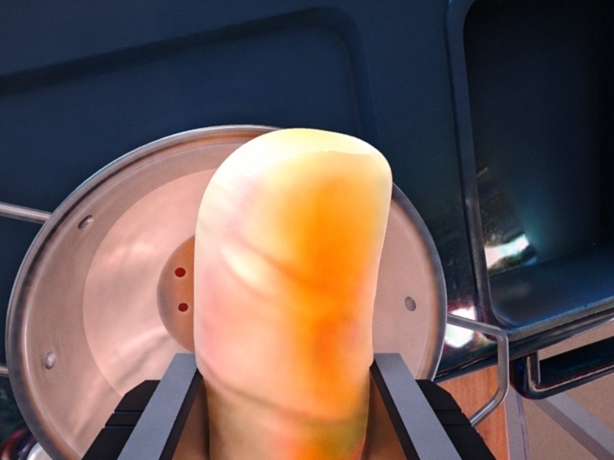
What's the range from the camera to the bread seen at 286,392 (centimetres)?
Answer: 7.4 cm
Could you check if the surface at 215,41 is closer to the camera than 30 cm? Yes or no?
Answer: Yes
Say the depth of the surface at 166,350. (Unit: centimetres)
Answer: 13.5 cm
Report the depth value at the surface at 172,108. (Unit: centimetres)
Answer: 12.5 cm
nearer the camera? the surface at 116,210 or the surface at 470,267
Answer: The surface at 116,210
Is the surface at 549,366 nearer the camera than the surface at 234,14, or is it the reverse?
Answer: The surface at 234,14
Estimate the true distance between the surface at 116,210 and the bread seen at 286,392. (Unit: centimetres)
Answer: 6.1 cm
